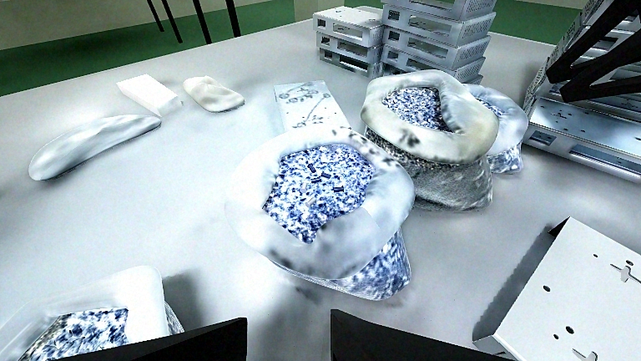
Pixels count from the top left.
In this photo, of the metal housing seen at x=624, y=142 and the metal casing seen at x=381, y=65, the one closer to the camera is the metal housing.
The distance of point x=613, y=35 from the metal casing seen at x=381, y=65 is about 278 millimetres.
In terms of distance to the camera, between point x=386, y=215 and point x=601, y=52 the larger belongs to point x=601, y=52.
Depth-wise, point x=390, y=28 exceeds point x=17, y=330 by 266 millimetres.
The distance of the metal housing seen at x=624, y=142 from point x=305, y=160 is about 355 millimetres.
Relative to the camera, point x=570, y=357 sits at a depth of 131 millimetres.
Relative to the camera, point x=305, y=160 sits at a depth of 207 millimetres.
